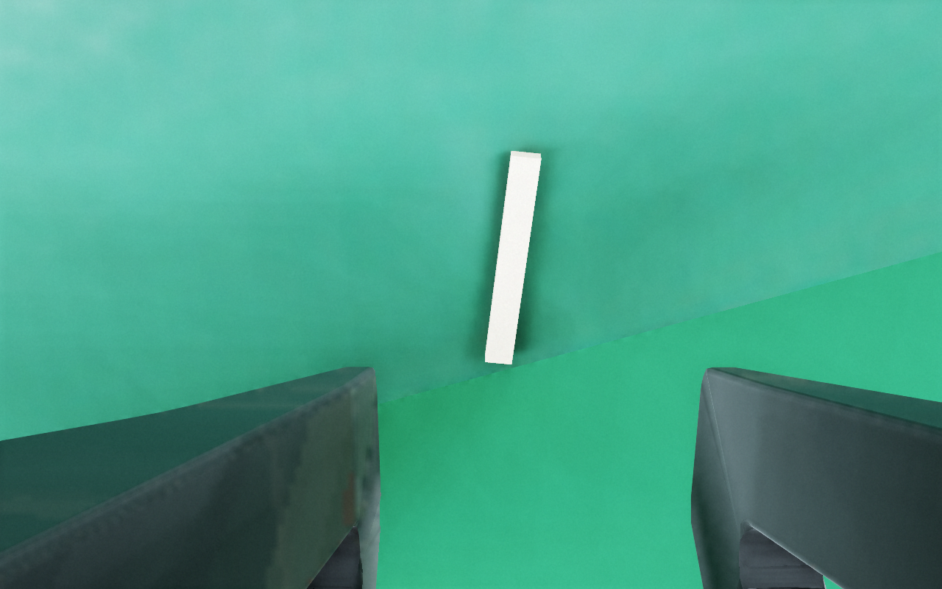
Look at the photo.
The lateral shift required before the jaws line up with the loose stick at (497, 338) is 3 mm left.
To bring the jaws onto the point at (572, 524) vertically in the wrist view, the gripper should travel 36 mm down.
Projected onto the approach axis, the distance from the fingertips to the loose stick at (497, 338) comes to 22 mm.
